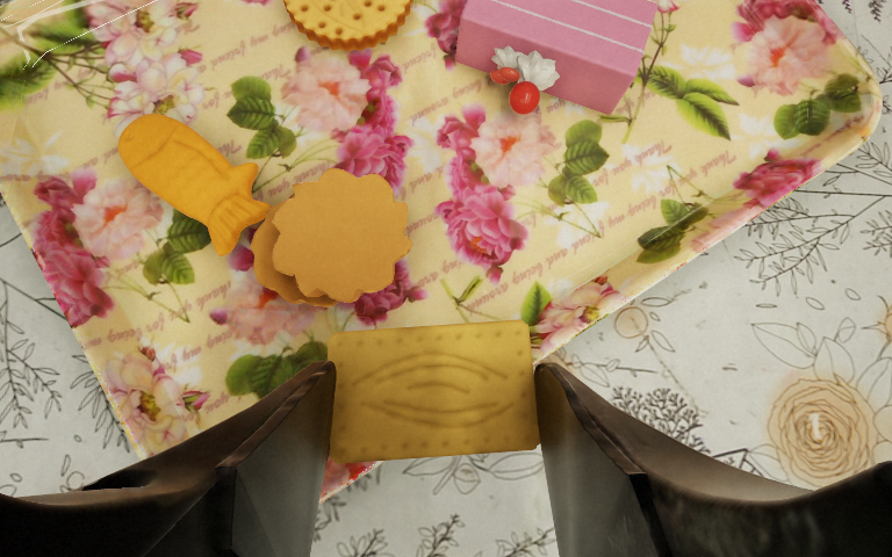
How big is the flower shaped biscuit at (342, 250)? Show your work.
Real size: about 4.4 cm
Edge pixels: (342, 169), (342, 301)
Size in the image = 301 - 169 = 132 px
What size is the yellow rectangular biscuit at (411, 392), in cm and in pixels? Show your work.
Real size: about 5.1 cm
Edge pixels: (334, 398), (533, 384)
Size in the image = sqrt((533 - 334)^2 + (398 - 384)^2) = 199 px
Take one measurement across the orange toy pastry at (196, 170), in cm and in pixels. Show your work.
Real size: about 5.6 cm
Edge pixels: (138, 117), (253, 223)
Size in the image = sqrt((253 - 138)^2 + (223 - 117)^2) = 156 px
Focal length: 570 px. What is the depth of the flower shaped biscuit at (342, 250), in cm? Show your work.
Distance = focal length * real size / size in the image = 570 * 4.4 / 132 = 19.0 cm
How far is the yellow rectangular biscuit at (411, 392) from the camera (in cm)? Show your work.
Distance = focal length * real size / size in the image = 570 * 5.1 / 199 = 14.6 cm
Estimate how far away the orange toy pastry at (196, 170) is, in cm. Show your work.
Distance = focal length * real size / size in the image = 570 * 5.6 / 156 = 20.5 cm
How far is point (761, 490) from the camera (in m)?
0.066
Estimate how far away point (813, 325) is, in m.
0.214
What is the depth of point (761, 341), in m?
0.212
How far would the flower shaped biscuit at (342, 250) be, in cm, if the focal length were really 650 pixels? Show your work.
Distance = focal length * real size / size in the image = 650 * 4.4 / 132 = 21.7 cm
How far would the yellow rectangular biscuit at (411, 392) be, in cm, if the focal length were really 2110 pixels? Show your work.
Distance = focal length * real size / size in the image = 2110 * 5.1 / 199 = 54.1 cm
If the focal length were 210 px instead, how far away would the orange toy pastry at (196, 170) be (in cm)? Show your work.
Distance = focal length * real size / size in the image = 210 * 5.6 / 156 = 7.5 cm
